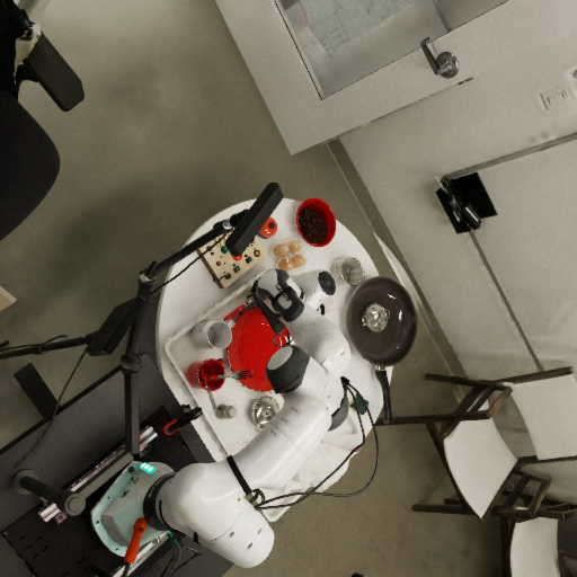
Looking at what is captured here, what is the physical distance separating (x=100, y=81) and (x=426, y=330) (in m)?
1.992

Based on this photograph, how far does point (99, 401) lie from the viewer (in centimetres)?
165.2

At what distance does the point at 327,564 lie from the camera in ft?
10.219

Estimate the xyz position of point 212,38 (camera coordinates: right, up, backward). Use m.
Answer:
(-0.333, 1.093, -3.058)

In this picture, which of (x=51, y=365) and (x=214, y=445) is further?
(x=51, y=365)

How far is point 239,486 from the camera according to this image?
4.375 feet

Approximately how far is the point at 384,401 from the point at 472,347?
129.4 centimetres

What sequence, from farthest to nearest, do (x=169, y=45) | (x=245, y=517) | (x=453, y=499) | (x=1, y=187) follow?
(x=453, y=499) → (x=169, y=45) → (x=1, y=187) → (x=245, y=517)

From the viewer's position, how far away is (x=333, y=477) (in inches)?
85.82

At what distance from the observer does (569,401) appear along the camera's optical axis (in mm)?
3086

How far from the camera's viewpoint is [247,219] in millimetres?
1371

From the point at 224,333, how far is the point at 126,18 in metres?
1.538

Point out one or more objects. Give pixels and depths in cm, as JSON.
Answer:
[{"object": "eggs", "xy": [293, 255], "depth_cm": 219.0}, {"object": "red bowl", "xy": [331, 225], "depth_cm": 232.6}, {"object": "pan", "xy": [384, 342], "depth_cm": 246.1}]

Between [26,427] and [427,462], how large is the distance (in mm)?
1994

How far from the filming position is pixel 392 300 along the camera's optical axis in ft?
8.209

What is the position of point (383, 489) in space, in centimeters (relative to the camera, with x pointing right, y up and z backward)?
(45.7, -96.4, -334.9)

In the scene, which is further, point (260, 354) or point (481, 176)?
point (481, 176)

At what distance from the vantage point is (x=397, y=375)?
3.477 meters
